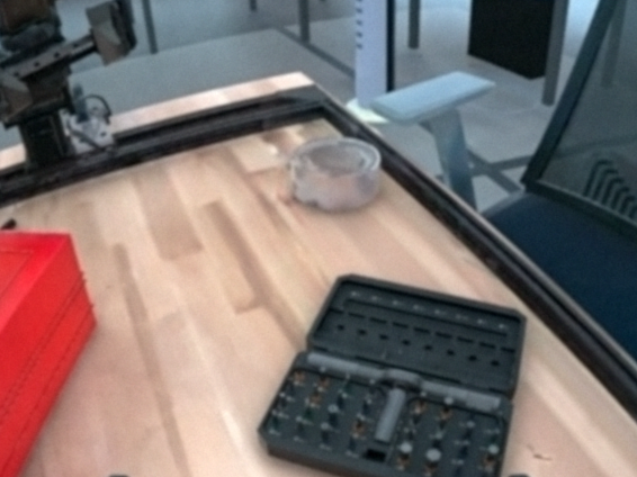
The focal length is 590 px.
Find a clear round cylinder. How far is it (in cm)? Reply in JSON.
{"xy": [329, 163], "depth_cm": 64.6}
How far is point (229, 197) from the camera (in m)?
0.633
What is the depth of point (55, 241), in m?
0.416
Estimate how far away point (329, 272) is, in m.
0.531
